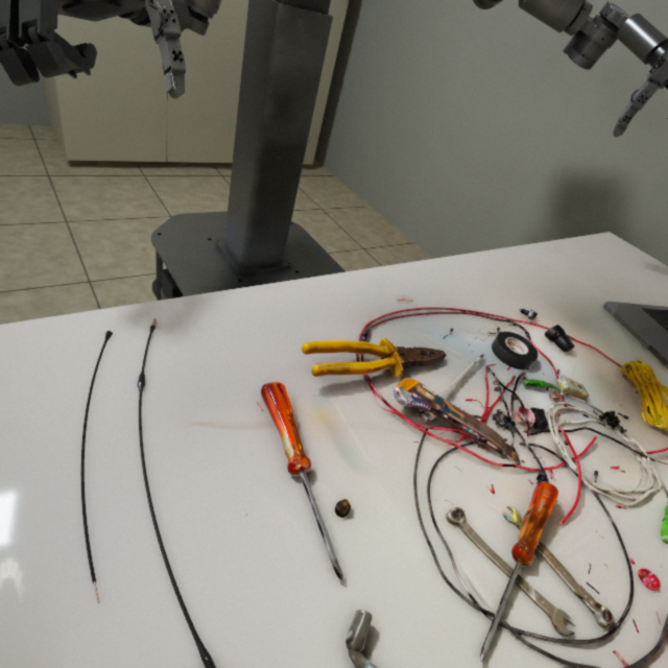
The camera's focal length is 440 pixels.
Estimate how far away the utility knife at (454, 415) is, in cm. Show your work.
Real size ≈ 14.7 cm
Endpoints: (396, 386), (505, 441)
Size in the image = √((505 − 396)² + (441 − 386)²) = 122 px
Distance = focal length × real size / size in the image = 440 × 14.7 / 122 = 53.0 cm
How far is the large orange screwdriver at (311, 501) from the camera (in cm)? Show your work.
Real size ≈ 20.0 cm
Endpoints: (270, 382), (336, 574)
Size in the image = √((336 − 270)² + (574 − 382)²) = 203 px
Distance = focal length × real size / size in the image = 440 × 20.0 / 203 = 43.3 cm
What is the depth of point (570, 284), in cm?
94.4
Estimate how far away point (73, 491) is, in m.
0.37
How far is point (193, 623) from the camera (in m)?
0.33
